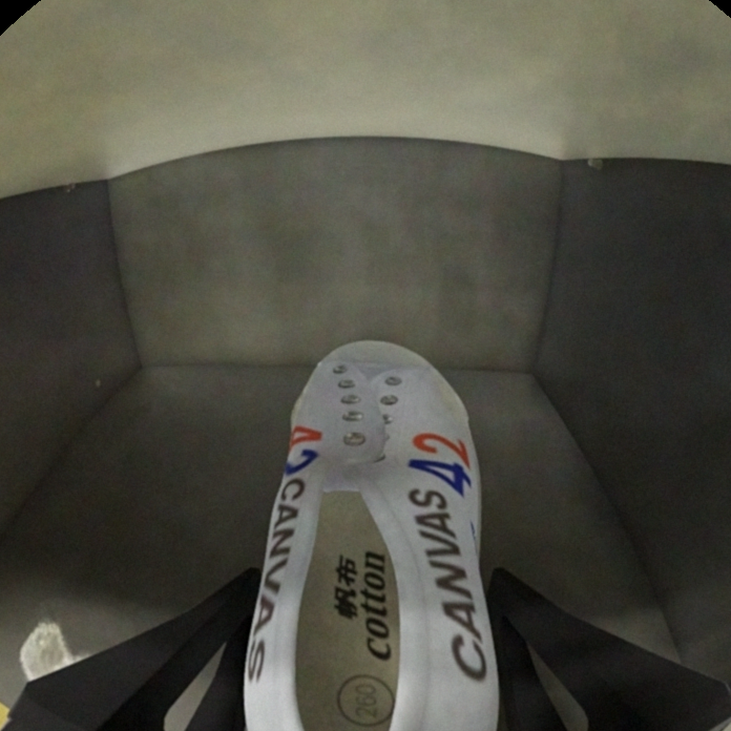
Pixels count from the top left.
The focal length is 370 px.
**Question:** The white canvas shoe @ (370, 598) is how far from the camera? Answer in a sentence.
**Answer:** The estimated depth of the white canvas shoe @ (370, 598) from the camera is 10.5 centimetres.

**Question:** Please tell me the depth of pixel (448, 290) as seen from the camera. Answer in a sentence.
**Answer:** The photo places pixel (448, 290) at a depth of 28.6 centimetres.

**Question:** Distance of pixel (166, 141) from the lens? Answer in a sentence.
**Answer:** From the lens, pixel (166, 141) is about 16.7 centimetres away.

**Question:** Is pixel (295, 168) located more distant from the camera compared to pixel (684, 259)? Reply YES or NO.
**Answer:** YES

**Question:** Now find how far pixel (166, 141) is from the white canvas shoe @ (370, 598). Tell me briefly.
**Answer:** Straight-line distance, the white canvas shoe @ (370, 598) to pixel (166, 141): 24.5 centimetres.

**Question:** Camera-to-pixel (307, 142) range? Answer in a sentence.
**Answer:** Pixel (307, 142) sits 24.1 centimetres from the camera.

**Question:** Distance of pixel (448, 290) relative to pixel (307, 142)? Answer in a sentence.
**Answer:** The distance of pixel (307, 142) from pixel (448, 290) is about 15.8 centimetres.

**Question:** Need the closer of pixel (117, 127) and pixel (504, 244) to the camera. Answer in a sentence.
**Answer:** Of pixel (117, 127) and pixel (504, 244), the lower depth value goes to pixel (117, 127).

